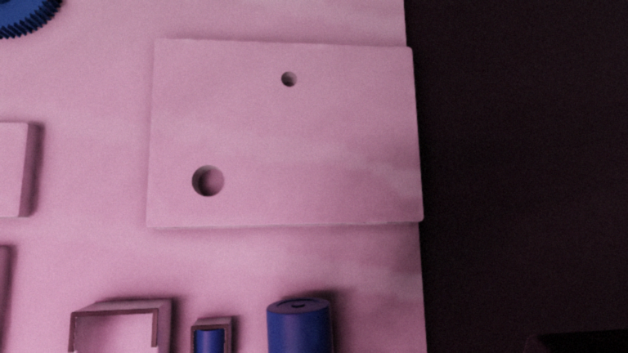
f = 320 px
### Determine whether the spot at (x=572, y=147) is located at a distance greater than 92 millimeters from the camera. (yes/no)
yes

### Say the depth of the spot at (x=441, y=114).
Roughly 215 millimeters.

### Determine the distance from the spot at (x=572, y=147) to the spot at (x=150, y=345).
They're about 287 millimeters apart.

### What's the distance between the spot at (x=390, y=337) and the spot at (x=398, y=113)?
It's about 129 millimeters.

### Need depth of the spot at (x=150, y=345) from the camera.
Somewhere near 167 millimeters.

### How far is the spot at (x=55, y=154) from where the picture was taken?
About 180 millimeters.

